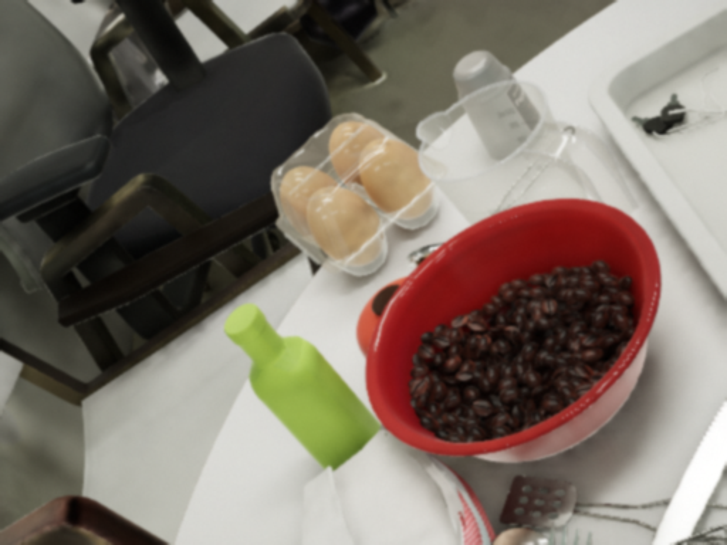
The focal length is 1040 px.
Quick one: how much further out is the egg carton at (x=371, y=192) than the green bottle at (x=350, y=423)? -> 11 centimetres behind.
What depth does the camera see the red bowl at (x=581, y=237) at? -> 56 centimetres, roughly.
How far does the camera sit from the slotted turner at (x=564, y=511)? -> The camera is 49 centimetres from the slotted turner at (x=564, y=511).
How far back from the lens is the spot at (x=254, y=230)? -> 127 centimetres or so.
